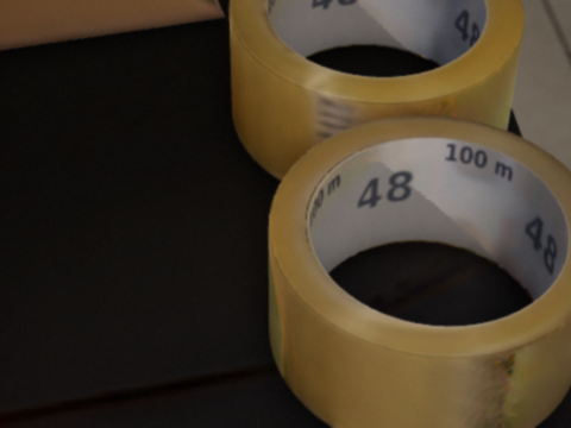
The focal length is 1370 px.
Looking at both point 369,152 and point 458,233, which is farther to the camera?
point 458,233

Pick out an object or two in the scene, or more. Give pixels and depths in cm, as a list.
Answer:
- yellow tape roll (350, 372): 40.0 cm

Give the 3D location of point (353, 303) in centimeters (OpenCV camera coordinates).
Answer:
(2.0, 2.6, 39.5)

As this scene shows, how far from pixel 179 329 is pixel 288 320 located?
5.5cm

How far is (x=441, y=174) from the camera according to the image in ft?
1.495

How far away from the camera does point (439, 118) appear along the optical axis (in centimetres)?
45.2

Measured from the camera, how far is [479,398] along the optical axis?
0.398 meters

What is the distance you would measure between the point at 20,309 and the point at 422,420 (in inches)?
5.65

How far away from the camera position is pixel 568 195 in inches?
16.81

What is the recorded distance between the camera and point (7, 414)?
1.408 ft

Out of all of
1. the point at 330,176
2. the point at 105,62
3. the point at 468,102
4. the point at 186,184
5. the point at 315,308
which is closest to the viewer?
the point at 315,308

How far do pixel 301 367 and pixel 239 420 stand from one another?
2.8 cm

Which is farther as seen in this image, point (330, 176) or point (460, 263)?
point (460, 263)

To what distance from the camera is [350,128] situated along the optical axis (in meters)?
0.447

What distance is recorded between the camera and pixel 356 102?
1.499ft

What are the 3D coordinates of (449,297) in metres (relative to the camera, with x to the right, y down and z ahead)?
(0.056, 0.029, 0.464)

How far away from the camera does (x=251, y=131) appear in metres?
0.499

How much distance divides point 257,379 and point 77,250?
0.085m
